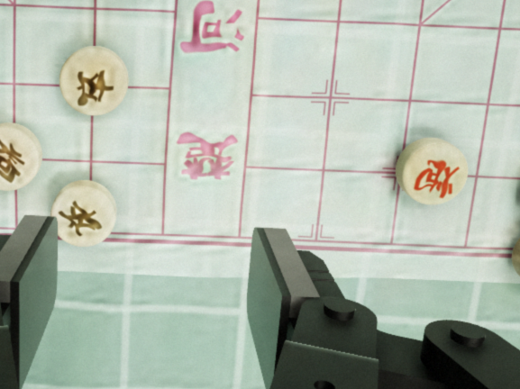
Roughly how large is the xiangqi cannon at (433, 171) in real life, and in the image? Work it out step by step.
Real size ~ 2.6 cm
Opposite edges: (402, 151), (460, 190)
Size in the image = sqrt((460 - 402)**2 + (190 - 151)**2) = 70 px
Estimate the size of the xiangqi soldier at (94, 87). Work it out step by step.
Real size ~ 2.5 cm
Opposite edges: (94, 45), (94, 115)
Size in the image = 115 - 45 = 70 px
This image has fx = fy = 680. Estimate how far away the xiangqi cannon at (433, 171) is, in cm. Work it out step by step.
Depth = focal length * real size / size in the image = 680 * 2.6 / 70 = 25.3 cm
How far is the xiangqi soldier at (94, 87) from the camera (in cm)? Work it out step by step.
Depth = focal length * real size / size in the image = 680 * 2.5 / 70 = 24.3 cm
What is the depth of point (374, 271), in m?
0.278
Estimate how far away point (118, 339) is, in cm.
28.6
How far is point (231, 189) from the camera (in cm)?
26.9
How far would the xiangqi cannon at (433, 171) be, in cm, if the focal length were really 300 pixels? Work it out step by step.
Depth = focal length * real size / size in the image = 300 * 2.6 / 70 = 11.1 cm
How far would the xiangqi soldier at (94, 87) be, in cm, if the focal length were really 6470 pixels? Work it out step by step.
Depth = focal length * real size / size in the image = 6470 * 2.5 / 70 = 231.1 cm
